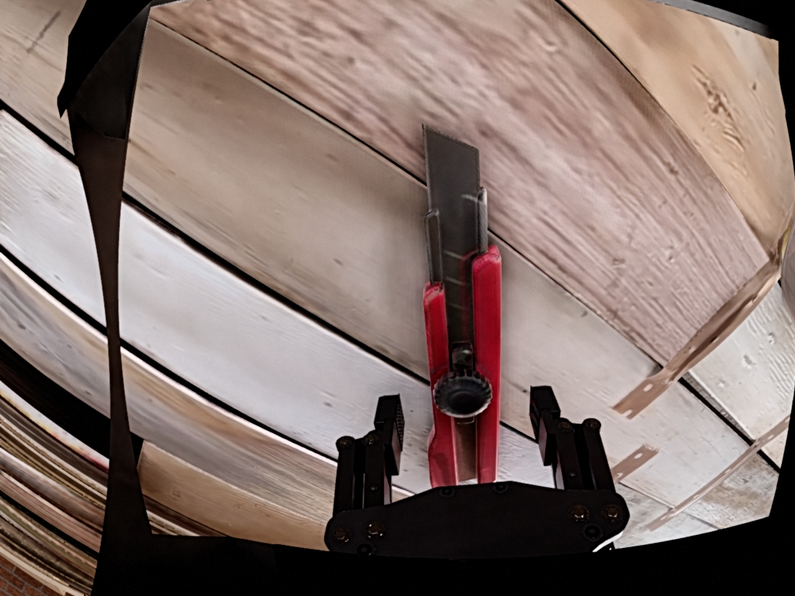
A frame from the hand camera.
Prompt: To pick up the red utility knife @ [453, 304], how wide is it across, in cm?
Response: 2.8 cm

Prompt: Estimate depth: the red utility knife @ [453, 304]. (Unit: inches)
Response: 6.2 in

